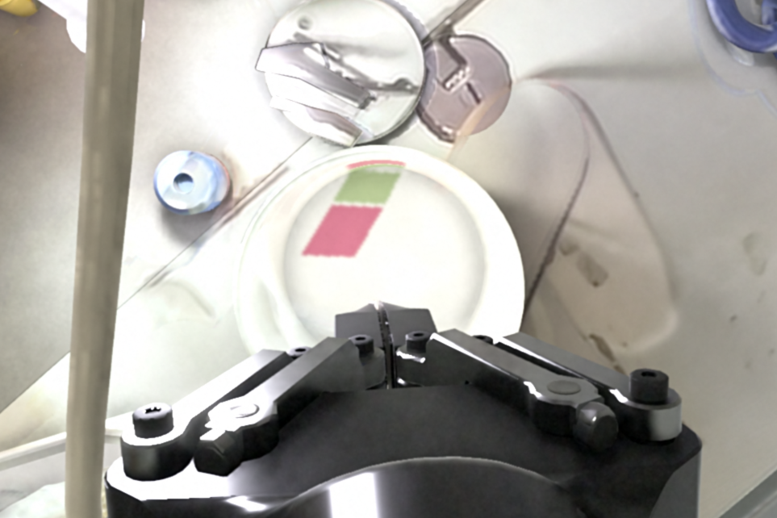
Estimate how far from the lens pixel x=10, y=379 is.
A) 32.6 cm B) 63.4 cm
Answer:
A) 32.6 cm
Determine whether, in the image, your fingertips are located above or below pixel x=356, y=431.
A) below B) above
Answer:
B) above
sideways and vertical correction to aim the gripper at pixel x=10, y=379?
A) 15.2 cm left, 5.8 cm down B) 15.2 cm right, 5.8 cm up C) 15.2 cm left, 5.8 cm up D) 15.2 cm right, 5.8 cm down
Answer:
A) 15.2 cm left, 5.8 cm down
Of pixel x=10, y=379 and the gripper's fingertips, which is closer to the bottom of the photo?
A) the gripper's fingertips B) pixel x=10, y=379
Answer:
B) pixel x=10, y=379
